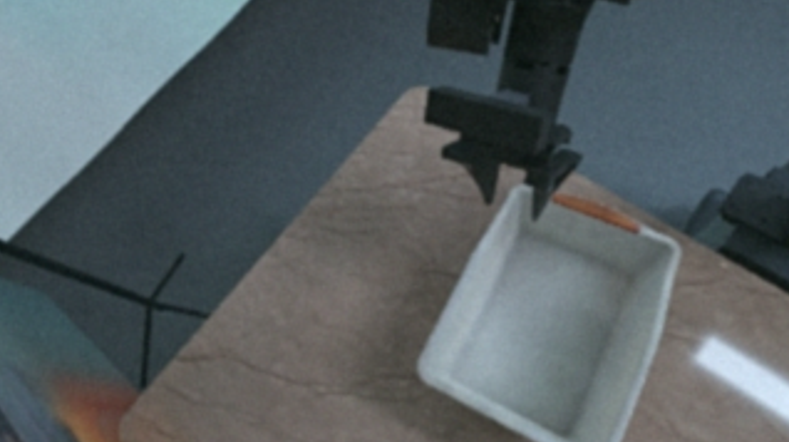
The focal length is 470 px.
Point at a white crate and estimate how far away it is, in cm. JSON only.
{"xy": [561, 341], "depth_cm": 59.9}
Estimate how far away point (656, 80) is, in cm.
153.9
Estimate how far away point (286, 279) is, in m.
0.689
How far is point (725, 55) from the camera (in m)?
1.531
